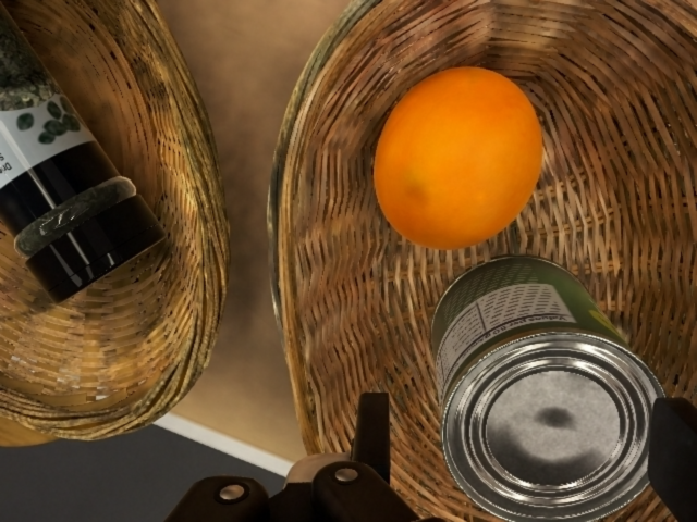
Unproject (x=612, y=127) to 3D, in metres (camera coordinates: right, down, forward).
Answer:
(0.093, -0.047, 0.237)

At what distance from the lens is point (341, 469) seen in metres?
0.12

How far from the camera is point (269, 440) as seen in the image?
1.083 ft

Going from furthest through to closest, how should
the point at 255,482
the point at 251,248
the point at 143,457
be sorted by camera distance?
the point at 143,457 → the point at 251,248 → the point at 255,482

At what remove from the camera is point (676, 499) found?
14.3cm

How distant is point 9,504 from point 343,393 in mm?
1709

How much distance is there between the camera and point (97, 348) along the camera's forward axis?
27.5 centimetres

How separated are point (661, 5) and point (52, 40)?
223 mm

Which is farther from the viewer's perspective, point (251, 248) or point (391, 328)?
point (251, 248)

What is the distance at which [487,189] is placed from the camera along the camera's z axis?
0.20m

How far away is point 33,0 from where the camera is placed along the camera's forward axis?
0.871 ft

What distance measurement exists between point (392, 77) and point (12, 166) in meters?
0.14

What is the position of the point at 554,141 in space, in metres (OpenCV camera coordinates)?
(0.076, -0.044, 0.248)

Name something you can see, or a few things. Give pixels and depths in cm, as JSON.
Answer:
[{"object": "orange fruit", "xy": [459, 146], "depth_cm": 19.7}, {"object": "can", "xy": [517, 382], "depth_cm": 19.8}]

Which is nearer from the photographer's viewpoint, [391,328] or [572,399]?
[572,399]

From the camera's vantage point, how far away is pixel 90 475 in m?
1.59

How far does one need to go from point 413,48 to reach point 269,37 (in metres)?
0.08

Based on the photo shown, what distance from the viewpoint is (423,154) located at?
200 millimetres
